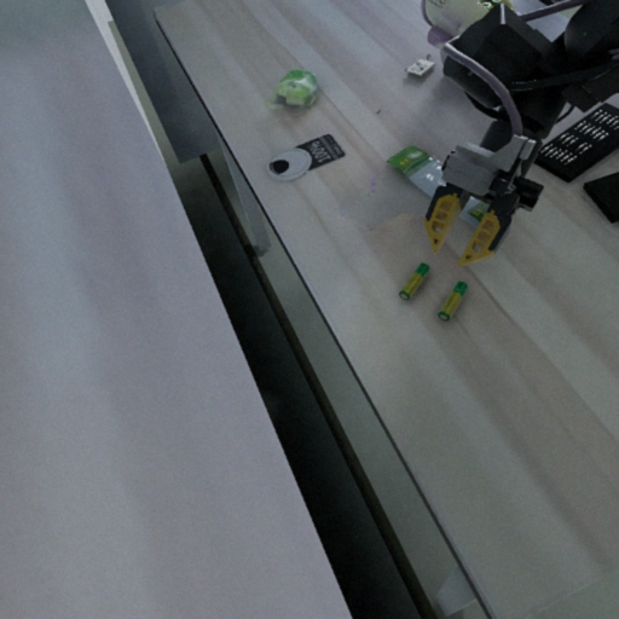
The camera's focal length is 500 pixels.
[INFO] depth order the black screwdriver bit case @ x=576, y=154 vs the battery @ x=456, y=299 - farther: the black screwdriver bit case
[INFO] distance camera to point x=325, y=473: 119.9 cm
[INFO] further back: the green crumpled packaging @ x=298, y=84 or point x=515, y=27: the green crumpled packaging @ x=298, y=84
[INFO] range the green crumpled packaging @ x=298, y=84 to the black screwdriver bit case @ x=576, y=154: 41.5 cm
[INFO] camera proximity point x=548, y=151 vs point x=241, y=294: point x=548, y=151
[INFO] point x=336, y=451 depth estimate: 122.4 cm
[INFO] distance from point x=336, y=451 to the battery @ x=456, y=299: 77.3 cm
